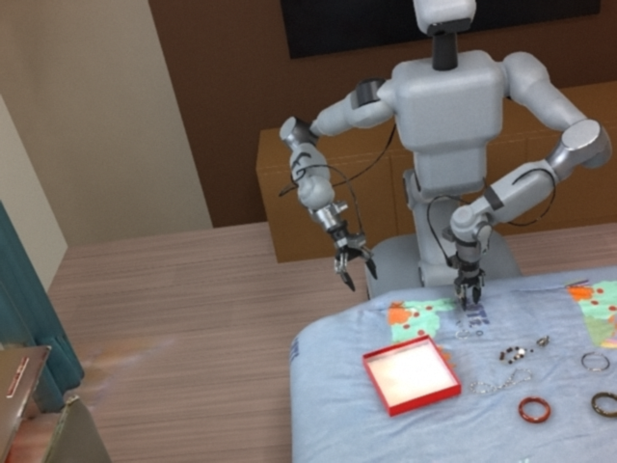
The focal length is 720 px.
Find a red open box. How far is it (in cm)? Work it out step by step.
Pixel: (409, 377)
Opposite edges: (374, 386), (446, 362)
Span in the image = √((446 - 374)² + (386 - 362)²) = 76 px
Real span ≈ 21.1 cm
Distance from the camera = focal length × real span / span in the image = 720 × 21.1 / 76 = 199.9 cm
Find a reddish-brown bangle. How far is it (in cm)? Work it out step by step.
Pixel: (524, 402)
Opposite edges: (518, 409), (550, 409)
Span in the image = 550 - 518 = 32 px
Real span ≈ 7.7 cm
Distance from the camera = focal length × real span / span in the image = 720 × 7.7 / 32 = 173.2 cm
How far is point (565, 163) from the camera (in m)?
1.80
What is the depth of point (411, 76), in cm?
201.7
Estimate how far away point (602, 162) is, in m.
1.81
